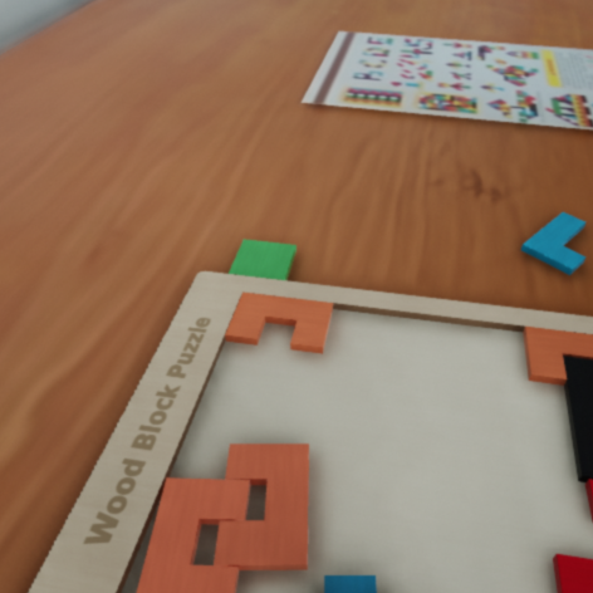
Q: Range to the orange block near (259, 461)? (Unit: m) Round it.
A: 0.20 metres
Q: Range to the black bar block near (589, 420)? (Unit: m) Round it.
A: 0.21 metres
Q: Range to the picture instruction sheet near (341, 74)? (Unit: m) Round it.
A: 0.47 metres
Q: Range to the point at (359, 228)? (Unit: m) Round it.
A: 0.32 metres
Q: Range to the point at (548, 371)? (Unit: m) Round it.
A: 0.23 metres
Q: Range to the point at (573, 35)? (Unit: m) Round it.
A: 0.55 metres
